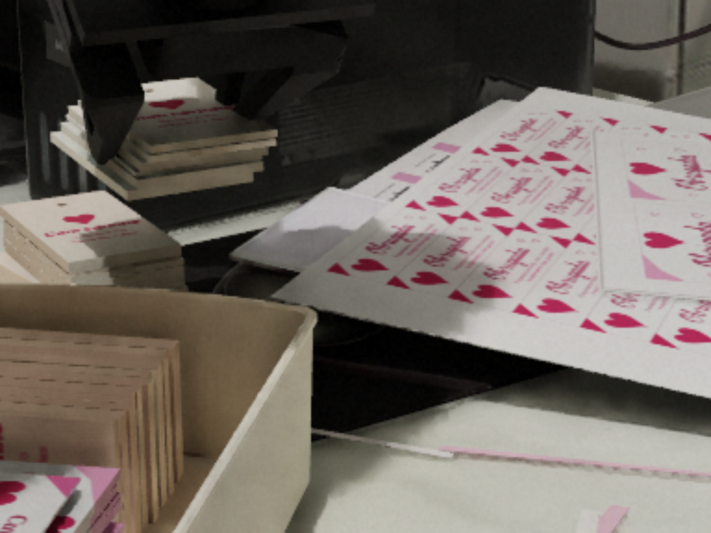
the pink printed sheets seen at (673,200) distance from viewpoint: 84.1 centimeters.
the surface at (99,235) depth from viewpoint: 78.2 centimeters.
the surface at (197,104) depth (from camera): 72.2 centimeters.
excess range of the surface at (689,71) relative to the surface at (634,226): 44.1 centimeters.
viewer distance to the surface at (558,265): 77.3 centimeters.
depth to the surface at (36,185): 95.4 centimeters.
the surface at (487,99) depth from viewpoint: 102.7 centimeters.
